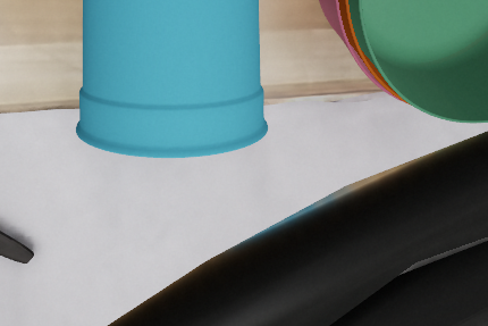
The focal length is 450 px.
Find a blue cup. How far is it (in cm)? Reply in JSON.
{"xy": [199, 28], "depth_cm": 14.1}
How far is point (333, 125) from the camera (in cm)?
23.6
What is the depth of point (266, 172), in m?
0.24
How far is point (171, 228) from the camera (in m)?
0.24
